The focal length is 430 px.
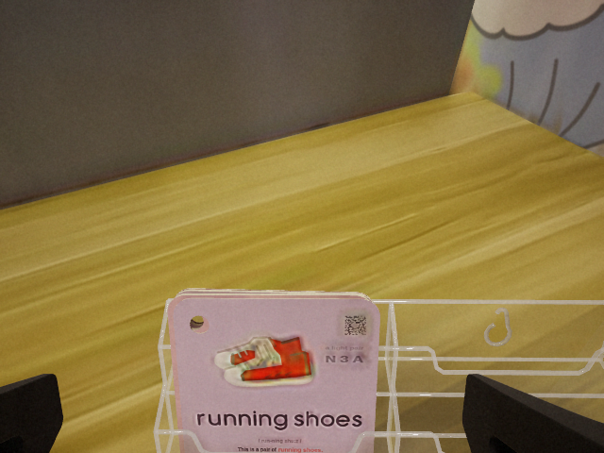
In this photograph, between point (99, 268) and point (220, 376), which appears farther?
point (99, 268)

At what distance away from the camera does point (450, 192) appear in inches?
15.68

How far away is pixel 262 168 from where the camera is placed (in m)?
0.431

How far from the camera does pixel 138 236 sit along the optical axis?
1.171 ft

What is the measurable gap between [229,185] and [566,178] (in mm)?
324

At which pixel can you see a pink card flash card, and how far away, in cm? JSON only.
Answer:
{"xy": [178, 416], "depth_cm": 17.7}

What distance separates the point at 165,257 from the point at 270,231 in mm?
86

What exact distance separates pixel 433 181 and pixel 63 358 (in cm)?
33.5

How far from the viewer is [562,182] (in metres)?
0.409

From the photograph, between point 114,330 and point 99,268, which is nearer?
point 114,330

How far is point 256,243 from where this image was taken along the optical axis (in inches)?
13.77

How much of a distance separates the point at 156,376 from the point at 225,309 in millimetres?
130

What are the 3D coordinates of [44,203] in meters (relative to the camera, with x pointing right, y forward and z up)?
(-0.234, 0.391, 0.021)

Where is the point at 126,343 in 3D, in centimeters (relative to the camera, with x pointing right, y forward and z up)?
(-11.4, 27.9, -7.6)

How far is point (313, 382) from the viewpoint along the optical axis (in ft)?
0.560

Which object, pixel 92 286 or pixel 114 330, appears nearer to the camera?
pixel 114 330

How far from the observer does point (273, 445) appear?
17.9cm

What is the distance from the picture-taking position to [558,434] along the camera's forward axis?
0.225 ft
